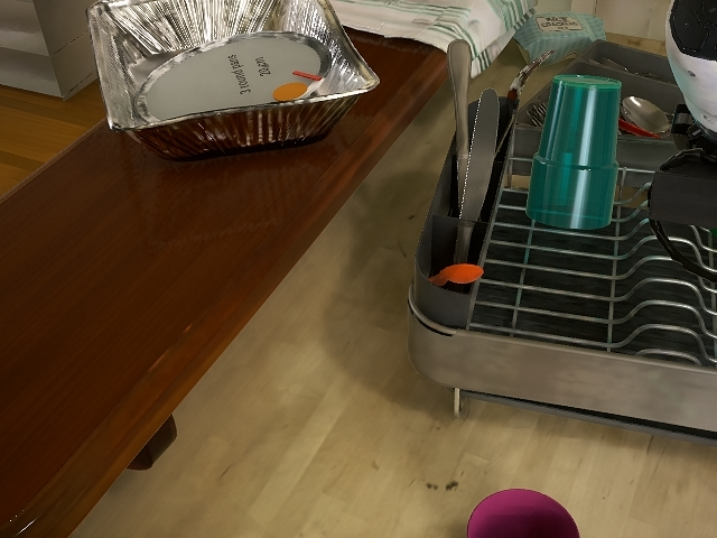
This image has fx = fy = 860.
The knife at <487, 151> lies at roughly 74.8cm from the camera.
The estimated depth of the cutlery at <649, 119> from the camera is 107.7cm.
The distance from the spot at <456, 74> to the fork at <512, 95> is 7.3cm.
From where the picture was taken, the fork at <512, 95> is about 86.8cm away.
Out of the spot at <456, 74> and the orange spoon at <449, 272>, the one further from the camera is the spot at <456, 74>.
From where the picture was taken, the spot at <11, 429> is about 57.7cm away.
